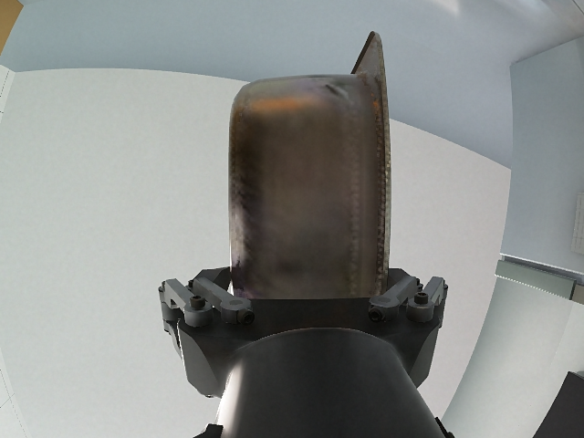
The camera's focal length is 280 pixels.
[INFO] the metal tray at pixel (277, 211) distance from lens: 15.9 centimeters
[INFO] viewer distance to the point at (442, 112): 123.0 centimeters
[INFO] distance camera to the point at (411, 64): 89.1 centimeters
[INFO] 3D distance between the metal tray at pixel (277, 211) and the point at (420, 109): 142.6 centimeters
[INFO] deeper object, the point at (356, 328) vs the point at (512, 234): the point at (512, 234)
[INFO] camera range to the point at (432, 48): 74.8 centimeters
